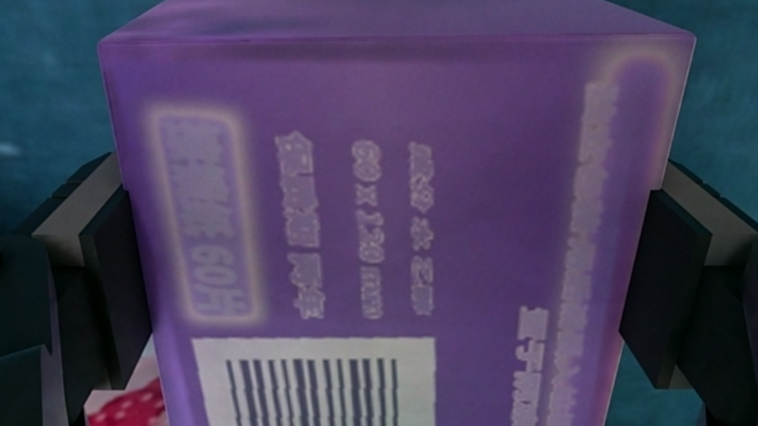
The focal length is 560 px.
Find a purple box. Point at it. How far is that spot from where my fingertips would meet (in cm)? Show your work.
Where the fingertips would meet: pixel (379, 176), depth ~ 9.8 cm
Purple box: pixel (387, 143), depth ~ 6.7 cm
Ahead = object depth - fingertip depth = 6.7 - 9.8 = -3.1 cm
Right of the fingertips ~ 0.0 cm
Down from the fingertips ~ -0.6 cm
Straight-line distance = sqrt(ahead**2 + right**2 + down**2) = sqrt((-3.1)**2 + 0.0**2 + (-0.6)**2) = 3.2 cm
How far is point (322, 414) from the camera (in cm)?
8.4
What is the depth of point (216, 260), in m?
0.074
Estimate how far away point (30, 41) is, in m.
0.151
